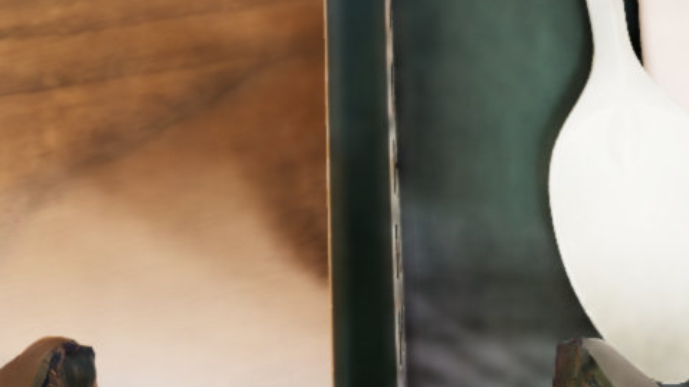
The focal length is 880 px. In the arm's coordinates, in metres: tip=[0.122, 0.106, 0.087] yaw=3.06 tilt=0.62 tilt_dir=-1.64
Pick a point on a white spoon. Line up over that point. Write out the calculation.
White spoon: at (673, 299)
Where the gripper would land: (326, 305)
Gap right in the image ~ 0.073 m
Gap up in the image ~ 0.003 m
Image right, in the arm's axes = (cos(yaw), sin(yaw)) = (cos(3.06), sin(3.06)) = (-0.997, 0.082)
Image up, in the arm's axes = (-sin(yaw), cos(yaw)) = (-0.082, -0.997)
Move = gap right * image right + gap up * image up = 0.073 * (-0.997, 0.082) + 0.003 * (-0.082, -0.997) = (-0.073, 0.003) m
Goal = tip + move = (0.122, 0.106) + (-0.073, 0.003) = (0.049, 0.109) m
Length of the move = sqrt((-0.073)**2 + 0.003**2) = 0.073 m
Lined up already (within 0.02 m)? 0.073 >= 0.02, so no
